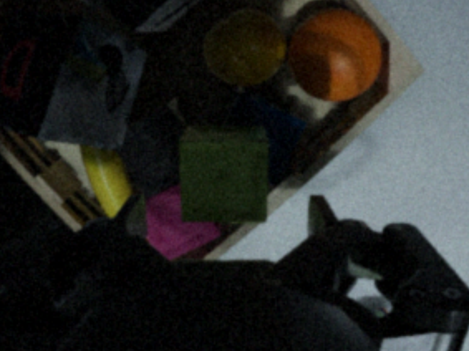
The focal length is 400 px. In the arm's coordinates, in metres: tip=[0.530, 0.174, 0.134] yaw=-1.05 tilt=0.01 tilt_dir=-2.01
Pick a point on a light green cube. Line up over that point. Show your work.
Light green cube: at (224, 187)
Going straight down, the gripper lands at: (229, 179)
Gap right in the image ≈ -0.002 m
Gap up in the image ≈ -0.006 m
Image right, in the arm's axes = (cos(yaw), sin(yaw)) = (cos(-1.05), sin(-1.05)) = (0.498, -0.867)
Image up, in the arm's axes = (-sin(yaw), cos(yaw)) = (0.867, 0.498)
Move = gap right × image right + gap up × image up = -0.002 × (0.498, -0.867) + (-0.006) × (0.867, 0.498) = (-0.006, -0.001) m
New position = tip + move = (0.530, 0.174) + (-0.006, -0.001) = (0.524, 0.173) m
Length of the move = √((-0.006)² + (-0.001)²) = 0.006 m
Lined up before moving (within 0.02 m)? 0.006 < 0.02, so yes
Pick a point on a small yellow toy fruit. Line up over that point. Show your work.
Small yellow toy fruit: at (234, 58)
Going straight down, the gripper lands at: (229, 179)
Gap right in the image ≈ 0.004 m
Gap up in the image ≈ 0.073 m
Image right, in the arm's axes = (cos(yaw), sin(yaw)) = (cos(-1.05), sin(-1.05)) = (0.498, -0.867)
Image up, in the arm's axes = (-sin(yaw), cos(yaw)) = (0.867, 0.498)
Move = gap right × image right + gap up × image up = 0.004 × (0.498, -0.867) + 0.073 × (0.867, 0.498) = (0.065, 0.033) m
New position = tip + move = (0.530, 0.174) + (0.065, 0.033) = (0.595, 0.207) m
Length of the move = √(0.065² + 0.033²) = 0.073 m
Lined up before moving (within 0.02 m)? 0.073 ≥ 0.02, so no
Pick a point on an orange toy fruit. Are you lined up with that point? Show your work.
Orange toy fruit: at (323, 40)
Going straight down, the gripper lands at: (229, 179)
Gap right in the image ≈ 0.066 m
Gap up in the image ≈ 0.087 m
Image right, in the arm's axes = (cos(yaw), sin(yaw)) = (cos(-1.05), sin(-1.05)) = (0.498, -0.867)
Image up, in the arm's axes = (-sin(yaw), cos(yaw)) = (0.867, 0.498)
Move = gap right × image right + gap up × image up = 0.066 × (0.498, -0.867) + 0.087 × (0.867, 0.498) = (0.108, -0.014) m
New position = tip + move = (0.530, 0.174) + (0.108, -0.014) = (0.638, 0.160) m
Length of the move = √(0.108² + (-0.014)²) = 0.109 m
Lined up (within 0.02 m)? 0.109 ≥ 0.02, so no
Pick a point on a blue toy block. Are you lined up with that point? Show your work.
Blue toy block: at (242, 108)
Going straight down, the gripper lands at: (229, 179)
Gap right in the image ≈ 0.010 m
Gap up in the image ≈ 0.037 m
Image right, in the arm's axes = (cos(yaw), sin(yaw)) = (cos(-1.05), sin(-1.05)) = (0.498, -0.867)
Image up, in the arm's axes = (-sin(yaw), cos(yaw)) = (0.867, 0.498)
Move = gap right × image right + gap up × image up = 0.010 × (0.498, -0.867) + 0.037 × (0.867, 0.498) = (0.037, 0.010) m
New position = tip + move = (0.530, 0.174) + (0.037, 0.010) = (0.567, 0.184) m
Length of the move = √(0.037² + 0.010²) = 0.038 m
Lined up (within 0.02 m)? 0.038 ≥ 0.02, so no
